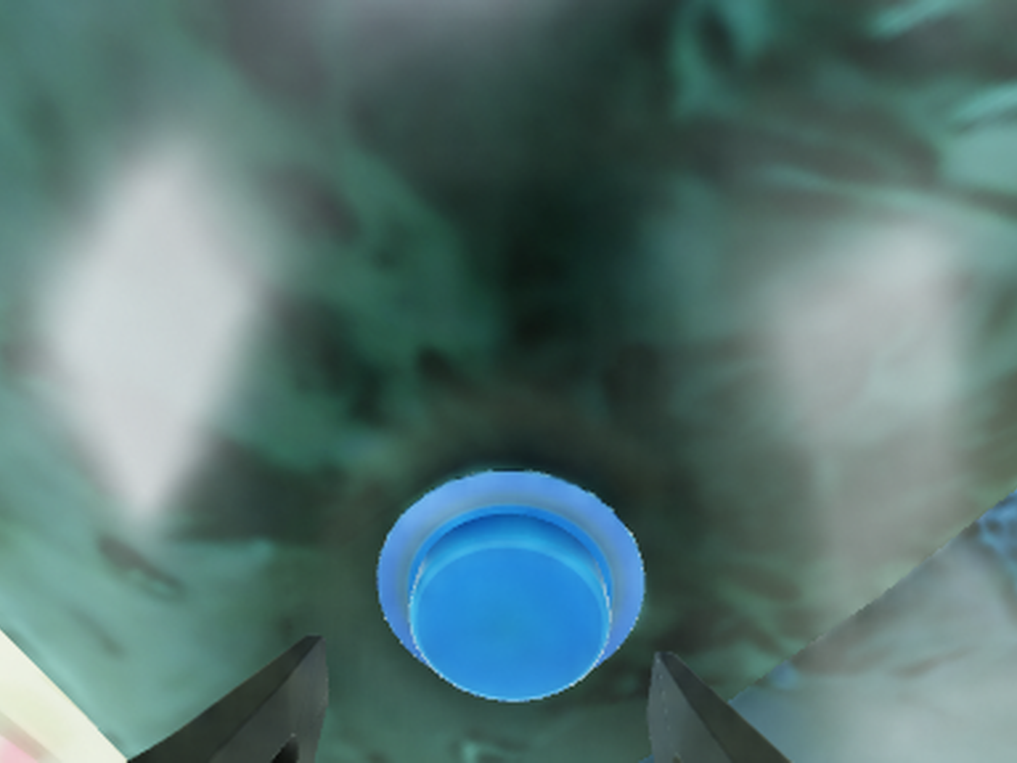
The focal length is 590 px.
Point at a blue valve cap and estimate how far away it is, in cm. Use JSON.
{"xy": [523, 578], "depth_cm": 10.3}
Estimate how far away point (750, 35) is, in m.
0.07
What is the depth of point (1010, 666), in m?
0.12
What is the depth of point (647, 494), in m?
0.11
